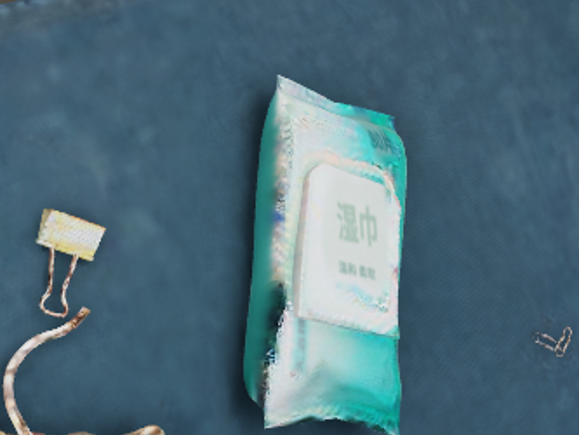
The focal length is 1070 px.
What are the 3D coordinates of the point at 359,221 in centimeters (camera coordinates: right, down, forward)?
(4.1, 0.3, 62.1)

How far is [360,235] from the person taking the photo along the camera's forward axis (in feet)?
2.033

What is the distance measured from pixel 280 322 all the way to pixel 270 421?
0.054m

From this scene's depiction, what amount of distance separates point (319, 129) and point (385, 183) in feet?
0.180

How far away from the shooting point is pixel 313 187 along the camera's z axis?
609 mm

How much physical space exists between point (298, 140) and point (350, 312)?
4.09 inches

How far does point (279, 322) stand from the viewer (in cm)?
58.5

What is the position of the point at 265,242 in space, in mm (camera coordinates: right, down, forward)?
(-14, 15, 617)

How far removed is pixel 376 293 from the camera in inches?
24.29

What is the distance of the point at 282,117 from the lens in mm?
625

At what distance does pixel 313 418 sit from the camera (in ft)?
1.946

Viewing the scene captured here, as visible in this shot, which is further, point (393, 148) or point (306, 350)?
point (393, 148)

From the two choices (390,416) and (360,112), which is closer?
(390,416)

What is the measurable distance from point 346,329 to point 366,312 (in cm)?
1.5

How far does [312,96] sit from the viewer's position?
2.143ft

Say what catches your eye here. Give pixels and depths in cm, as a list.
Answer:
- pale yellow binder clip (53, 221): 56.0 cm

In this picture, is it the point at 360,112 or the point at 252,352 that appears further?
the point at 360,112

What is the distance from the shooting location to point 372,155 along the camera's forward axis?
2.108 feet
